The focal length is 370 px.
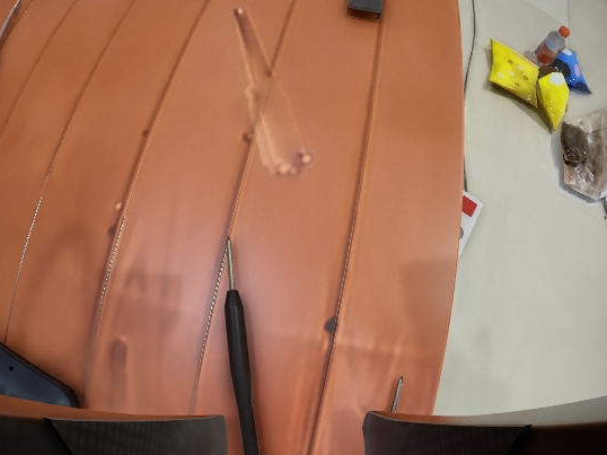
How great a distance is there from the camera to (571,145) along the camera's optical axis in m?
0.665

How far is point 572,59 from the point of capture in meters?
0.758

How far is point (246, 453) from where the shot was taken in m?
0.147

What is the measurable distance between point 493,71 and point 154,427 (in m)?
0.910

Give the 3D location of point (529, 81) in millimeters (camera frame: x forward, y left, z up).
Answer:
(727, -546, 346)

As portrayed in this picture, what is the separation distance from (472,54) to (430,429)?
3.024 ft

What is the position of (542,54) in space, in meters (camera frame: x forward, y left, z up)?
(0.747, -0.622, 0.443)

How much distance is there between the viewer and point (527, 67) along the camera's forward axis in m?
0.731

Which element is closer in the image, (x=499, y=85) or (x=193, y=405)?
(x=193, y=405)

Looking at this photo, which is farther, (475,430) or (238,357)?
(238,357)

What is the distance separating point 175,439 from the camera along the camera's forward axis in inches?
1.69

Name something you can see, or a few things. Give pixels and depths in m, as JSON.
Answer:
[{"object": "yellow snack bag", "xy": [515, 72], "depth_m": 0.727}, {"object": "dark flat rectangular panel", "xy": [40, 373], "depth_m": 0.147}, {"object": "clear plastic bag", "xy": [598, 129], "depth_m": 0.705}]

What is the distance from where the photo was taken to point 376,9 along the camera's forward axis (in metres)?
0.209

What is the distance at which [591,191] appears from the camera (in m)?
0.663

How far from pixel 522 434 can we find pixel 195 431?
48 millimetres

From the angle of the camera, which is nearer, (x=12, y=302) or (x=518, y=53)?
(x=12, y=302)

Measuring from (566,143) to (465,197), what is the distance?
0.319m

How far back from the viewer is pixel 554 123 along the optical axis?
2.187ft
